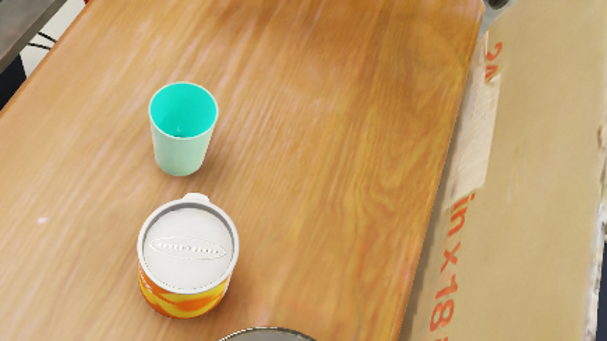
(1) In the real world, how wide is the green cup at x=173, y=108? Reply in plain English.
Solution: Just about 44 mm.
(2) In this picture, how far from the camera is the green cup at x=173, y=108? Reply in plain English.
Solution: 508 mm, roughly.
